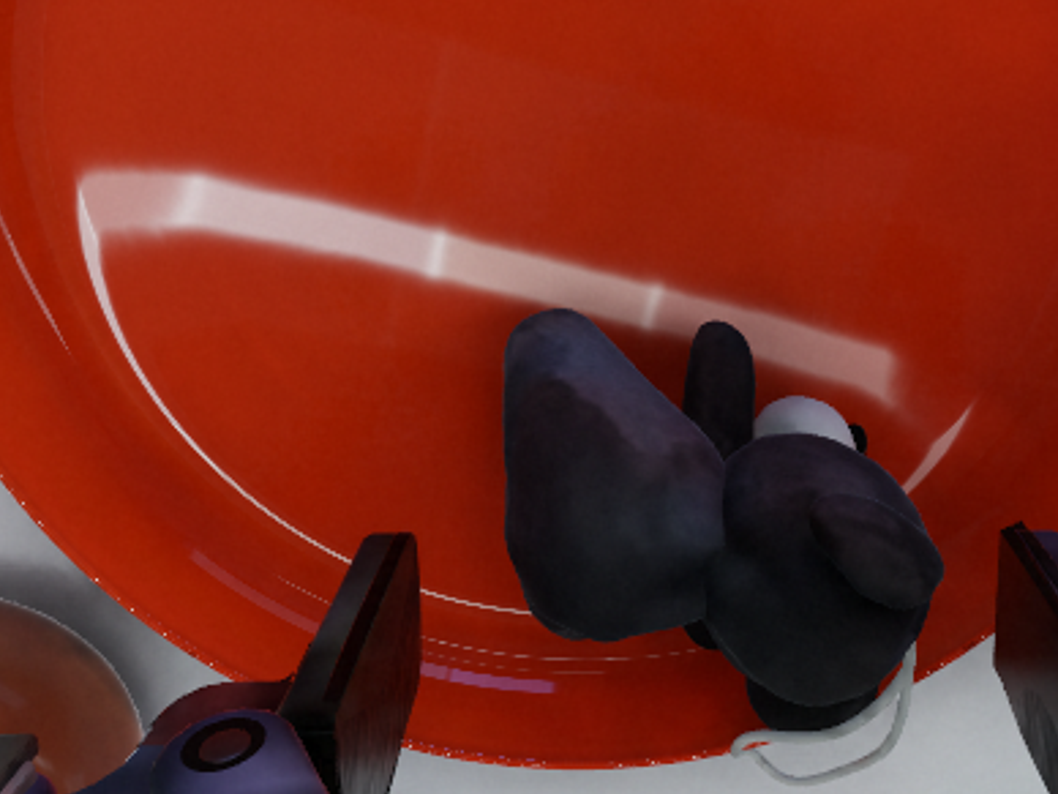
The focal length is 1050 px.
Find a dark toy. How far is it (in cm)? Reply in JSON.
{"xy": [827, 541], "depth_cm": 12.4}
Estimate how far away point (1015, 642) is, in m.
0.129
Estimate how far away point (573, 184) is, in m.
0.154
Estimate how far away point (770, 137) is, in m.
0.153
